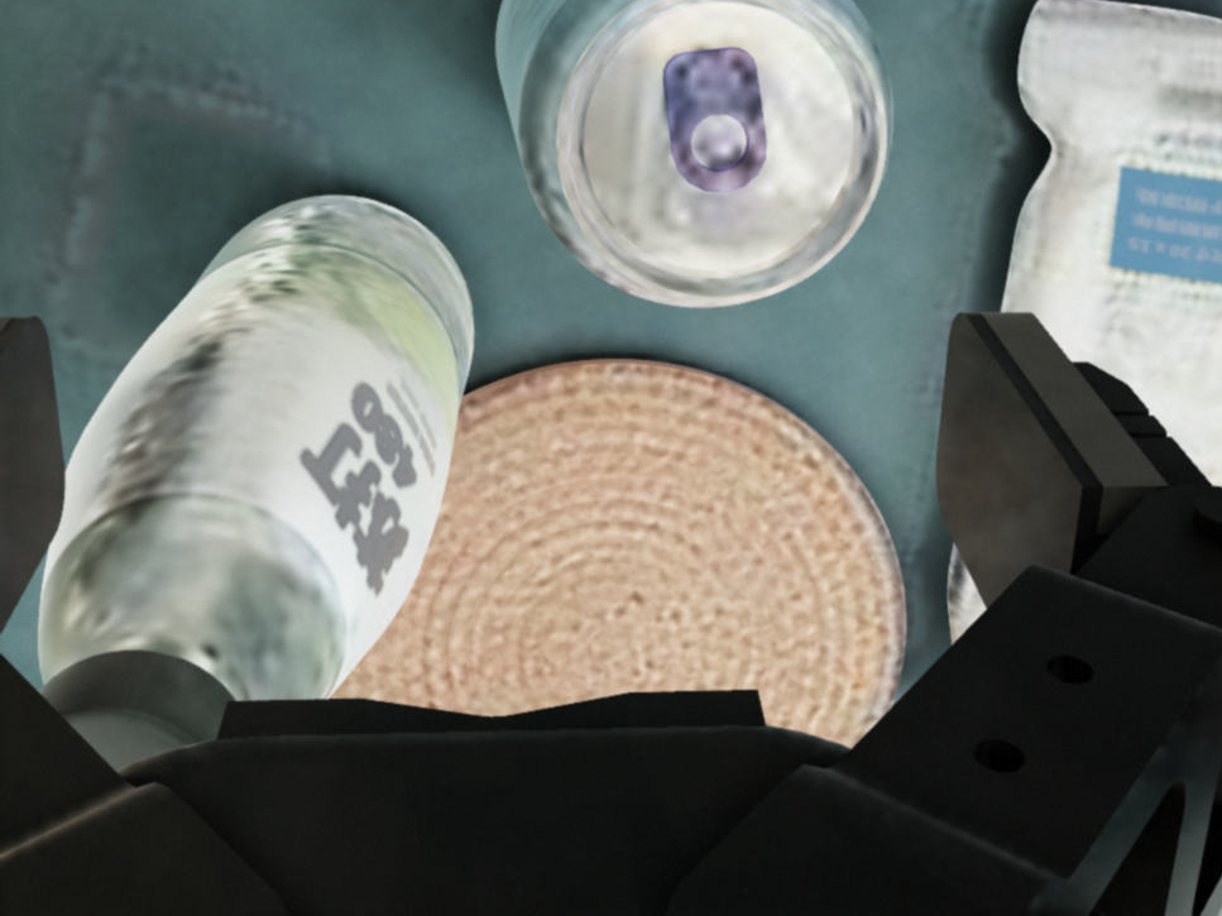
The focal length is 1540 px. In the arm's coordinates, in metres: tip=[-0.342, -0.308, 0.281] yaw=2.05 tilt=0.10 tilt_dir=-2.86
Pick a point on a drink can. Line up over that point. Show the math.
Drink can: pixel (683, 162)
Spot straight below the gripper: (504, 93)
Gap right in the image ≈ 0.030 m
Gap up in the image ≈ 0.001 m
Image right, in the arm's axes = (cos(yaw), sin(yaw)) = (cos(2.05), sin(2.05)) = (-0.461, 0.887)
Image up, in the arm's axes = (-sin(yaw), cos(yaw)) = (-0.887, -0.461)
Move = gap right · image right + gap up · image up = 0.030 · (-0.461, 0.887) + 0.001 · (-0.887, -0.461) = (-0.015, 0.026) m
New position = tip + move = (-0.342, -0.308) + (-0.015, 0.026) = (-0.357, -0.282) m
Distance to move = √((-0.015)² + 0.026²) = 0.030 m
Already lined up (within 0.02 m)? 0.030 ≥ 0.02, so no
